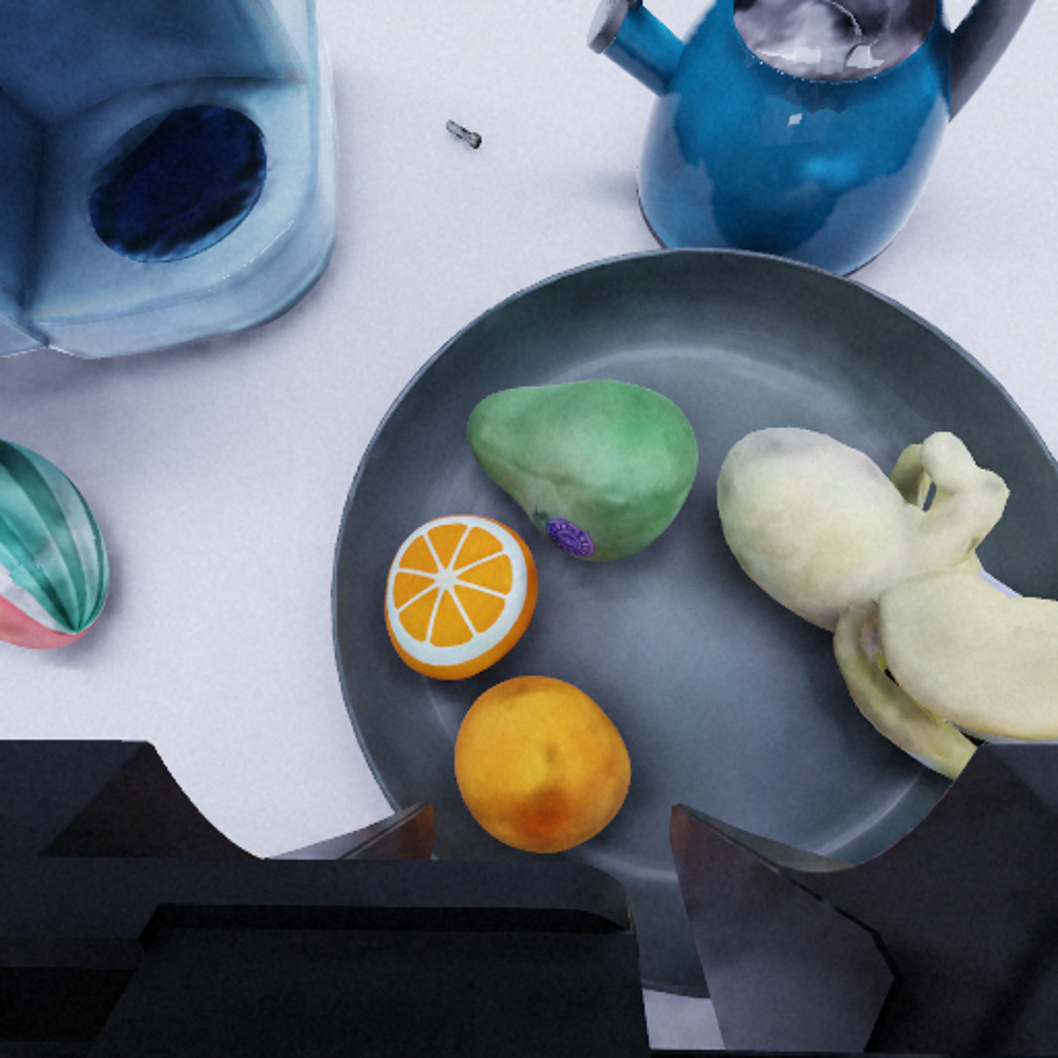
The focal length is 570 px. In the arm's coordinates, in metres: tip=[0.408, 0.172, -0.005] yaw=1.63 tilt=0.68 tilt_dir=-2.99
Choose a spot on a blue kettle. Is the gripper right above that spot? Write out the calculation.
Blue kettle: pixel (804, 160)
Going straight down, the gripper lands at: (556, 800)
Error right in the image ≈ 0.092 m
Error up in the image ≈ 0.213 m
Image right, in the arm's axes = (cos(yaw), sin(yaw)) = (cos(1.63), sin(1.63)) = (-0.059, 0.998)
Image up, in the arm's axes = (-sin(yaw), cos(yaw)) = (-0.998, -0.059)
Move = error right * image right + error up * image up = 0.092 * (-0.059, 0.998) + 0.213 * (-0.998, -0.059) = (-0.218, 0.079) m
Goal = tip + move = (0.408, 0.172) + (-0.218, 0.079) = (0.190, 0.251) m
Length of the move = sqrt((-0.218)^2 + 0.079^2) = 0.232 m
Lined up (within 0.02 m)? 0.232 >= 0.02, so no
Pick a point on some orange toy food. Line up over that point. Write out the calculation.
Orange toy food: pixel (536, 761)
Going straight down, the gripper lands at: (556, 800)
Error right in the image ≈ -0.005 m
Error up in the image ≈ 0.011 m
Image right, in the arm's axes = (cos(yaw), sin(yaw)) = (cos(1.63), sin(1.63)) = (-0.059, 0.998)
Image up, in the arm's axes = (-sin(yaw), cos(yaw)) = (-0.998, -0.059)
Move = error right * image right + error up * image up = -0.005 * (-0.059, 0.998) + 0.011 * (-0.998, -0.059) = (-0.011, -0.006) m
Goal = tip + move = (0.408, 0.172) + (-0.011, -0.006) = (0.397, 0.166) m
Length of the move = sqrt((-0.011)^2 + (-0.006)^2) = 0.013 m
Already lined up (within 0.02 m)? 0.013 < 0.02, so yes
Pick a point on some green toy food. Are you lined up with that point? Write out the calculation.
Green toy food: pixel (612, 505)
Going straight down, the gripper lands at: (556, 800)
Error right in the image ≈ 0.019 m
Error up in the image ≈ 0.087 m
Image right, in the arm's axes = (cos(yaw), sin(yaw)) = (cos(1.63), sin(1.63)) = (-0.059, 0.998)
Image up, in the arm's axes = (-sin(yaw), cos(yaw)) = (-0.998, -0.059)
Move = error right * image right + error up * image up = 0.019 * (-0.059, 0.998) + 0.087 * (-0.998, -0.059) = (-0.088, 0.014) m
Goal = tip + move = (0.408, 0.172) + (-0.088, 0.014) = (0.320, 0.186) m
Length of the move = sqrt((-0.088)^2 + 0.014^2) = 0.089 m
Lined up (within 0.02 m)? 0.089 >= 0.02, so no
